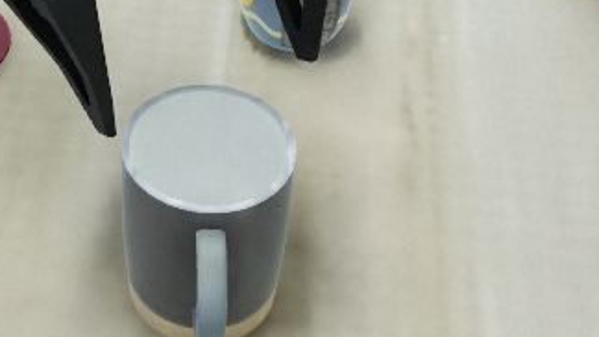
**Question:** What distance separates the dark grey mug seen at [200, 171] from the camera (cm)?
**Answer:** Looks like 62 cm.

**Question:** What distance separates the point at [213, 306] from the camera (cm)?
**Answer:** Looks like 53 cm.

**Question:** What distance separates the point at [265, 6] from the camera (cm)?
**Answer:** Looks like 73 cm.

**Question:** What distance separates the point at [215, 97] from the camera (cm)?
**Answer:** Looks like 59 cm.

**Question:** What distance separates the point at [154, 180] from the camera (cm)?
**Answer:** Looks like 61 cm.

